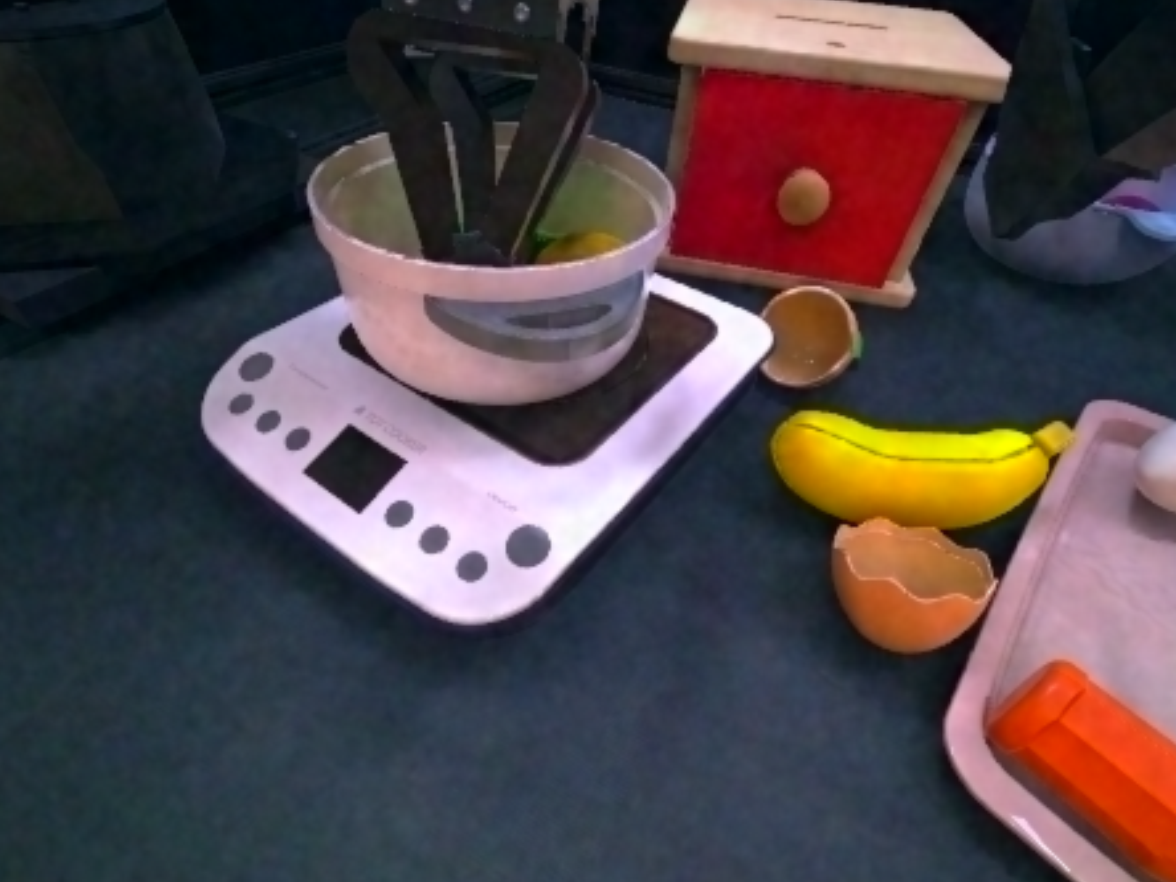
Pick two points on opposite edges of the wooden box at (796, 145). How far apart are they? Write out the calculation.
Actual span ≈ 13.4 cm
Edges: (673, 132), (958, 163)
Apparent span = sqrt((958 - 673)^2 + (163 - 132)^2) = 287 px
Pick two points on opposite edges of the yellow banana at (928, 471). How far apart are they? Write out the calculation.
Actual span ≈ 8.7 cm
Edges: (776, 465), (1046, 477)
Apparent span = sqrt((1046 - 776)^2 + (477 - 465)^2) = 270 px
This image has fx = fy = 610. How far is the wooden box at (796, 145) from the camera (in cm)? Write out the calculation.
Depth = focal length * actual span / apparent span = 610 * 13.4 / 287 = 28.5 cm
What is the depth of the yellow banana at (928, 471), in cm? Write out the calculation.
Depth = focal length * actual span / apparent span = 610 * 8.7 / 270 = 19.7 cm
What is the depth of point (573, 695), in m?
0.174
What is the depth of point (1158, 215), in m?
0.306
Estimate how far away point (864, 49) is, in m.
0.273
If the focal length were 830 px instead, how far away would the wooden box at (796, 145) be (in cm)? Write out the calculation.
Depth = focal length * actual span / apparent span = 830 * 13.4 / 287 = 38.8 cm
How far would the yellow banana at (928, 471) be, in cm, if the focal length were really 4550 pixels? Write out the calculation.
Depth = focal length * actual span / apparent span = 4550 * 8.7 / 270 = 146.6 cm
